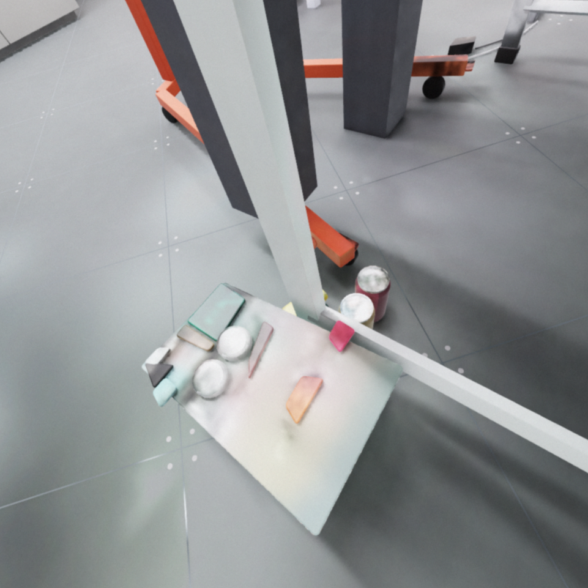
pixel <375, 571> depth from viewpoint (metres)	0.438
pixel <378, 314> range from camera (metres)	0.593
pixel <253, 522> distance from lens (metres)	0.490
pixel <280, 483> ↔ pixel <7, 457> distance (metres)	0.598
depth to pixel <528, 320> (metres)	0.578
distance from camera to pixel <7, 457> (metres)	0.603
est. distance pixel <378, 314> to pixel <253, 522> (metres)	0.406
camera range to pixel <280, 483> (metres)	0.361
